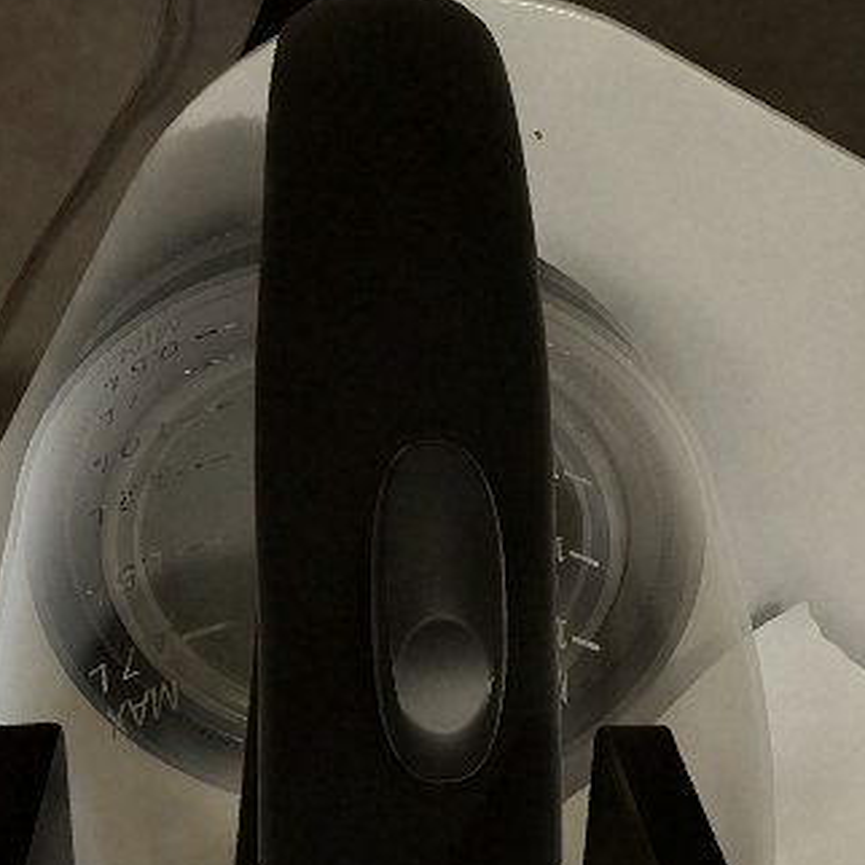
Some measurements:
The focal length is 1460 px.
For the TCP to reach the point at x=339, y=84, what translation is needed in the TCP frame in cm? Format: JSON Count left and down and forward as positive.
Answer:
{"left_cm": -0.3, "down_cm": -6.1, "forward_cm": 6.3}
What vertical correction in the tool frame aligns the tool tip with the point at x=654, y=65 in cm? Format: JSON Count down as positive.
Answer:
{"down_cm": -4.5}
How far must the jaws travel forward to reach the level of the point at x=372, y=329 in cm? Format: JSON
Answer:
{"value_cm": 3.0}
